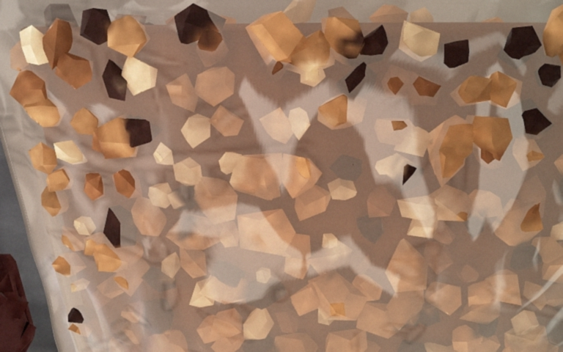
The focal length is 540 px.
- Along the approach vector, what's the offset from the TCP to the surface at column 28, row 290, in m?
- 0.020 m.
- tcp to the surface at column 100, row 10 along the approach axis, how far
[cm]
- 0.6 cm.
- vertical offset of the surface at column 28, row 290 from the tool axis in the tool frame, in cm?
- Down: 1.7 cm.
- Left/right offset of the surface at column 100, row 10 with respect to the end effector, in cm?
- Left: 2.6 cm.
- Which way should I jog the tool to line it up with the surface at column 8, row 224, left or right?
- Left.
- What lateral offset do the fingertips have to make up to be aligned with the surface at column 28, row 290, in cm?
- Left: 5.4 cm.
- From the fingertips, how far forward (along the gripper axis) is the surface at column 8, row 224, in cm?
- 2.0 cm.
